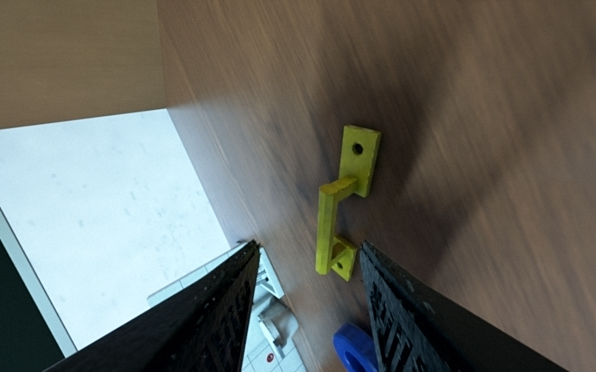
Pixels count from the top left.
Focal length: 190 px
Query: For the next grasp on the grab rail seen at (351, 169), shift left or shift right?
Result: right
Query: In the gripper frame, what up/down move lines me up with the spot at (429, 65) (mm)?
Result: up: 79
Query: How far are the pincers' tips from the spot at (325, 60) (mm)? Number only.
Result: 111
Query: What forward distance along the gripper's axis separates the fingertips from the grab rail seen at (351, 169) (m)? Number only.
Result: 0.049
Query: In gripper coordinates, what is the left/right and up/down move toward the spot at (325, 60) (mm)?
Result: right: 8, then up: 87
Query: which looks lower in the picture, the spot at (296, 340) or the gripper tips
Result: The spot at (296, 340)
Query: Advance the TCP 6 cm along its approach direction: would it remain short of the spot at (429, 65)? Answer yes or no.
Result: No
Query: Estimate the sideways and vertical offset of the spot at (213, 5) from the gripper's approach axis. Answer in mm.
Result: left: 97, then up: 146
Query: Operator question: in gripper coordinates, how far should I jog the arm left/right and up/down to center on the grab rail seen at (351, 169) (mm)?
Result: right: 27, then up: 24
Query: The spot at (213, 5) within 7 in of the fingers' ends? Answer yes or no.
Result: No
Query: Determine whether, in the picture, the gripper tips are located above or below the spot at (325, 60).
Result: Below
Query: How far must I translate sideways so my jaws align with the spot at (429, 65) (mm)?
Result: right: 48
